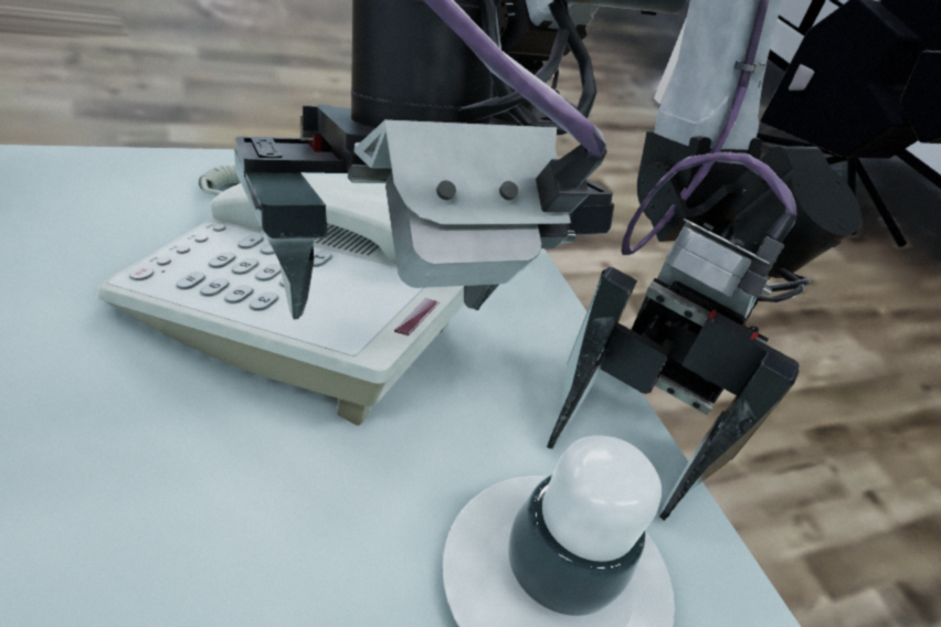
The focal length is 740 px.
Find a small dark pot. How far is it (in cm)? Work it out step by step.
Position in the image: (542, 558)
Edge pixels: (514, 519), (626, 589)
Apparent size = √((626 - 514)² + (589 - 519)²) = 132 px
Real size ≈ 6.9 cm
Distance = focal length × real size / apparent size = 740 × 6.9 / 132 = 38.7 cm
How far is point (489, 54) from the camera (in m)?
0.175
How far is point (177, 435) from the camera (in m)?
0.427
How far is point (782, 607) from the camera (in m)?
0.451
